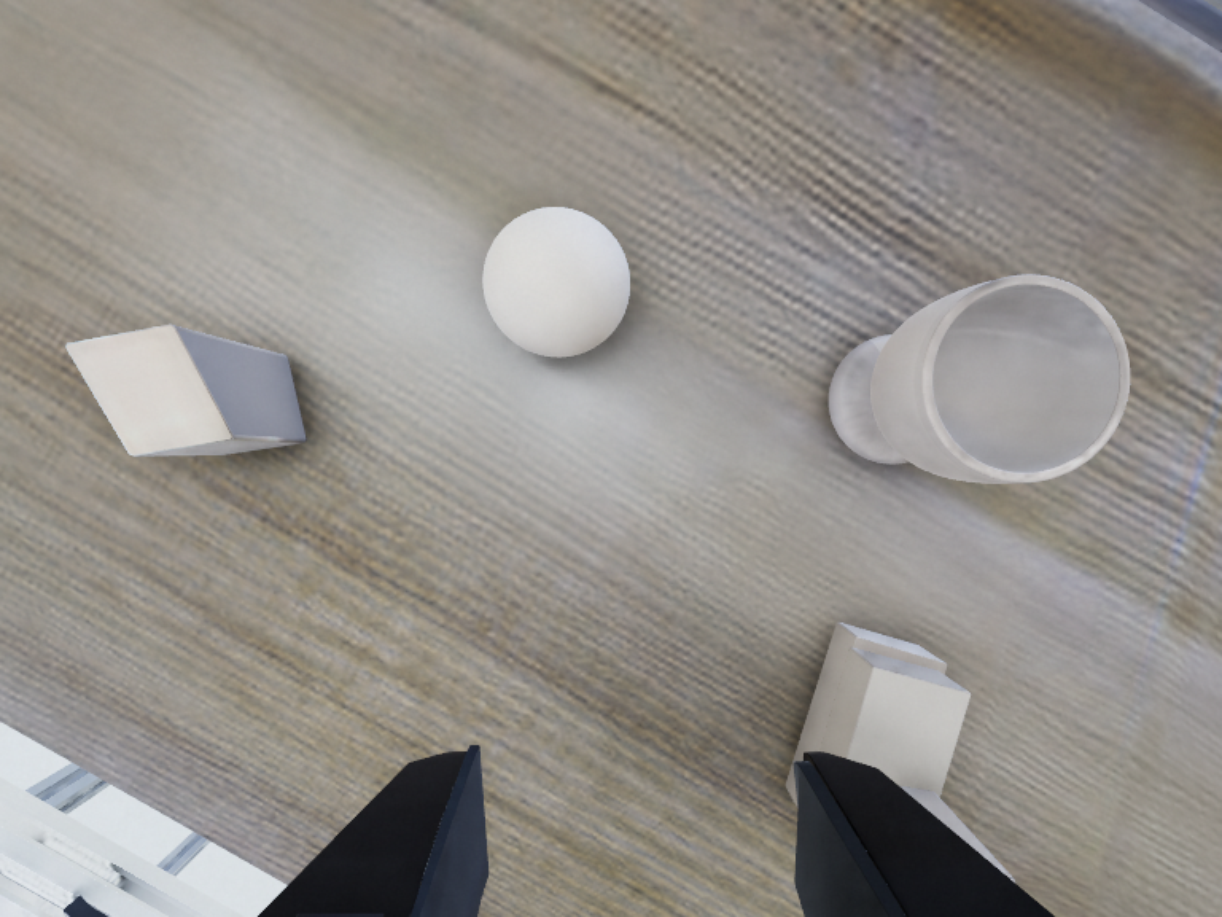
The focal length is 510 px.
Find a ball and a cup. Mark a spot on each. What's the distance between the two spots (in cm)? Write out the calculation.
Ball: pixel (557, 274), depth ≈ 13.2 cm
Cup: pixel (1052, 344), depth ≈ 12.9 cm
Difference across the image ≈ 12.6 cm
Depth difference = 13.2 - 12.9 = 0.3 cm
Straight-line distance = sqrt(difference across the image^2 + depth difference^2) = sqrt(12.6^2 + 0.3^2) = 12.6 cm
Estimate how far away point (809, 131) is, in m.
0.171
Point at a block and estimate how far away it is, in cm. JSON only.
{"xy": [202, 411], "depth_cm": 13.9}
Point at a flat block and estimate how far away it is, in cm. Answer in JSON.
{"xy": [864, 728], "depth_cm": 14.7}
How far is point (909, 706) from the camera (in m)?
0.147
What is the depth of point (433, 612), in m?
0.177
